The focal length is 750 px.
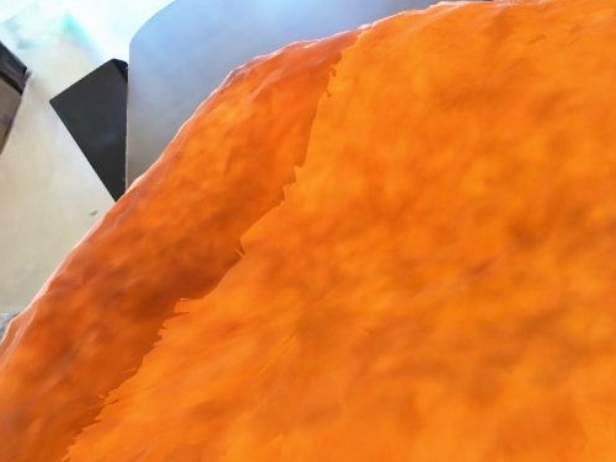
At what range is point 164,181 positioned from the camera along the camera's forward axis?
0.372 feet

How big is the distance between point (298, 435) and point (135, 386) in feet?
0.07

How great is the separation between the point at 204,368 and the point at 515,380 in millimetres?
32

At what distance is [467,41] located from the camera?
0.09 meters

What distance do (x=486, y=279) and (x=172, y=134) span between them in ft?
0.55

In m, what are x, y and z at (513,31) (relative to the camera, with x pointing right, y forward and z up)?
(0.025, 0.088, 0.024)

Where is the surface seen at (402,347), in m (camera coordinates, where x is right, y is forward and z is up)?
(0.009, 0.069, -0.011)

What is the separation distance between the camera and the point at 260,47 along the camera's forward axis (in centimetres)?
23.4

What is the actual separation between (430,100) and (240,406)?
0.142 feet

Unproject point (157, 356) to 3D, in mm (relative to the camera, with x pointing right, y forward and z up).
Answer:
(-15, 81, -13)

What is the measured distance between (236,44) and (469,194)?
0.582ft

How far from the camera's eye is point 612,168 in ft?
0.23

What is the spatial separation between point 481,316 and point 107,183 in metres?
0.25

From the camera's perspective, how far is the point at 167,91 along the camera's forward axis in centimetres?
25.0

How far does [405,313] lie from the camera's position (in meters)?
0.07

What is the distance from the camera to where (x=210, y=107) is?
0.12 meters

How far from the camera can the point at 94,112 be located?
294mm

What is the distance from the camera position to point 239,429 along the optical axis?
6.7cm
